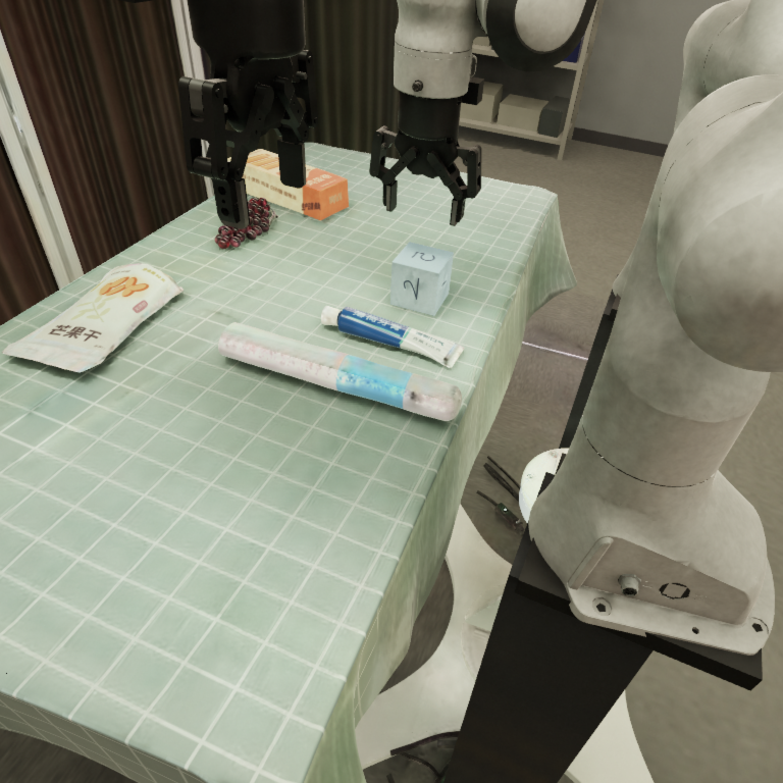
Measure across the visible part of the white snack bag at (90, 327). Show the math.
Real size ~ 19.5 cm
Opposite edges: (43, 362), (164, 273)
Size in the image = sqrt((164 - 43)**2 + (362 - 273)**2) = 150 px
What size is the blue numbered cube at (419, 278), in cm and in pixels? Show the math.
Real size ~ 9.8 cm
Opposite edges: (412, 309), (428, 245)
Size in the image = sqrt((428 - 412)**2 + (309 - 245)**2) = 66 px
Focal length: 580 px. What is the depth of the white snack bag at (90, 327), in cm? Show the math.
Distance = focal length * real size / size in the image = 580 * 19.5 / 150 = 75.4 cm
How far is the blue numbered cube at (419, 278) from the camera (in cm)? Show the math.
Distance = focal length * real size / size in the image = 580 * 9.8 / 66 = 86.1 cm
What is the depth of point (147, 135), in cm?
120.7
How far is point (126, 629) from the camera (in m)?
0.46
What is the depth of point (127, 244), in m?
1.18
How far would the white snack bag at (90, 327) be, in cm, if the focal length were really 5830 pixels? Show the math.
Distance = focal length * real size / size in the image = 5830 * 19.5 / 150 = 757.9 cm
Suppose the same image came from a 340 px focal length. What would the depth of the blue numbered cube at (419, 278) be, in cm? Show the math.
Distance = focal length * real size / size in the image = 340 * 9.8 / 66 = 50.5 cm
